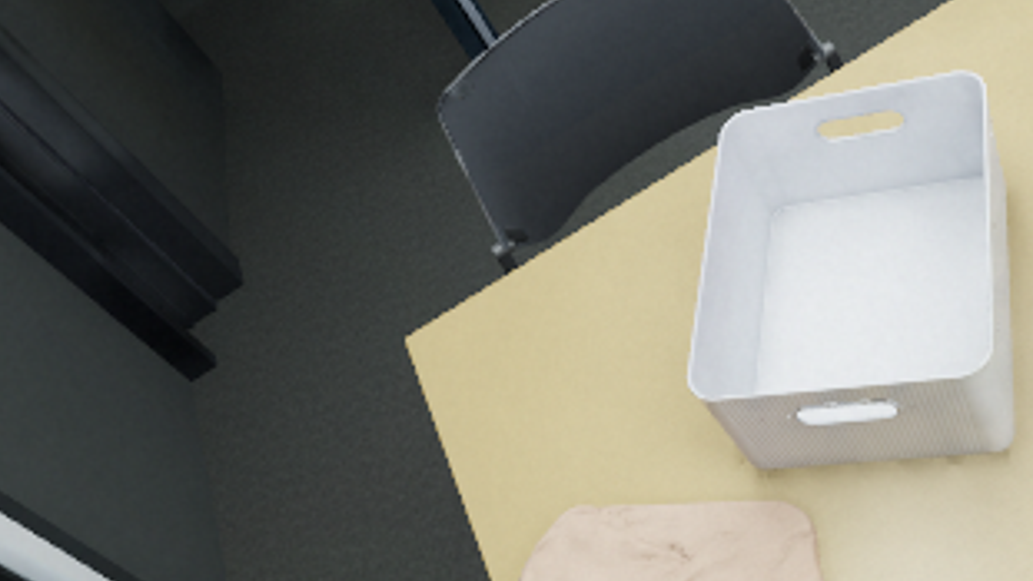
Looking through the camera, the white plastic bin near (901, 290) is about 1.41 m away.
In reality, the white plastic bin near (901, 290) is 0.31 m wide.
The range from the camera to the chair near (719, 38) is 1.74 m.
